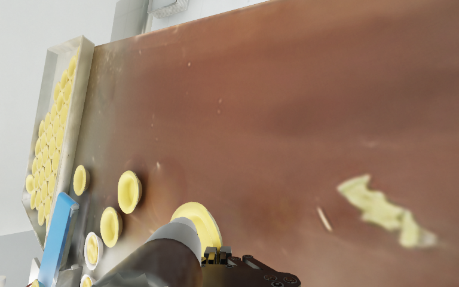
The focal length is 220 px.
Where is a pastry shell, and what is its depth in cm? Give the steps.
Position in the image: (72, 71)
Endpoints: (69, 79), (74, 55)
Size in pixels = sqrt((74 - 69)**2 + (79 - 55)**2) = 25 px
True size ~ 7.7 cm
Distance = focal length * true size / size in pixels = 220 * 7.7 / 25 = 67.8 cm
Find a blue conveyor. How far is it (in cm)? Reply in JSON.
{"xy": [52, 259], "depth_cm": 50.6}
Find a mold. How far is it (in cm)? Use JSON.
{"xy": [92, 260], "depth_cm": 45.6}
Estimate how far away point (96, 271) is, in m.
0.470
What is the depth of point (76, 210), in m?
0.496
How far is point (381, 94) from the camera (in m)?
0.180
